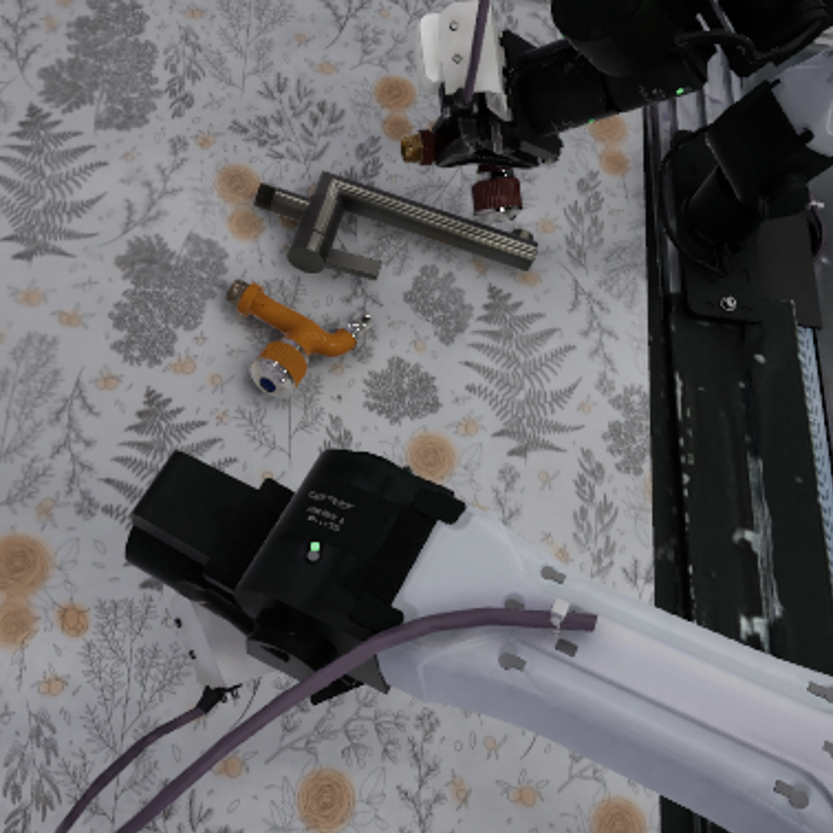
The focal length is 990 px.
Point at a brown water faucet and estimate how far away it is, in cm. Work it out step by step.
Pixel: (505, 201)
Edges: (471, 193), (519, 193)
Size in pixels = 519 − 471 = 48 px
Real size ≈ 3.6 cm
Distance from the camera = focal length × real size ÷ size in pixels = 990 × 3.6 ÷ 48 = 74.2 cm
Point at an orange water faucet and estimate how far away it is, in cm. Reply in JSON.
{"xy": [252, 300], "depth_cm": 77.7}
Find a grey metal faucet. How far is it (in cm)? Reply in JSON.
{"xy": [305, 250], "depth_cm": 79.4}
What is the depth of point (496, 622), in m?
0.327
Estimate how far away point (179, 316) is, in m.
0.790
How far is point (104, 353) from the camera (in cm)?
76.8
